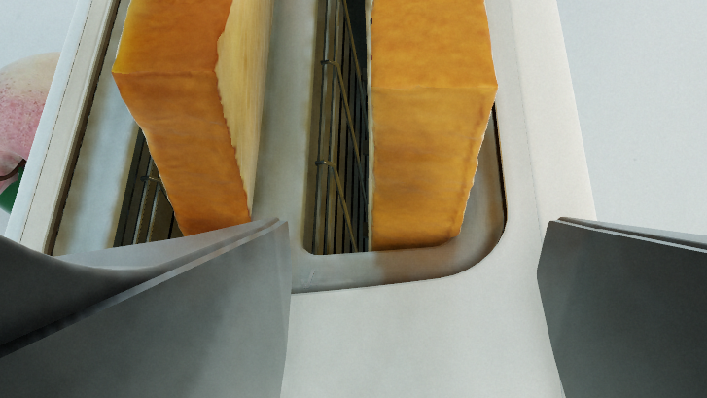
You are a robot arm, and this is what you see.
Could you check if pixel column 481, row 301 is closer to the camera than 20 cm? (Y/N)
Y
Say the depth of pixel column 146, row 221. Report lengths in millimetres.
~194 mm
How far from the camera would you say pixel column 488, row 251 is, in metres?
~0.149 m
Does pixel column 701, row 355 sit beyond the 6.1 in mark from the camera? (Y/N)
N
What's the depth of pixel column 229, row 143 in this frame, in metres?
~0.142 m
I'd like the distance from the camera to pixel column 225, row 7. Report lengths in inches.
~5.2 in
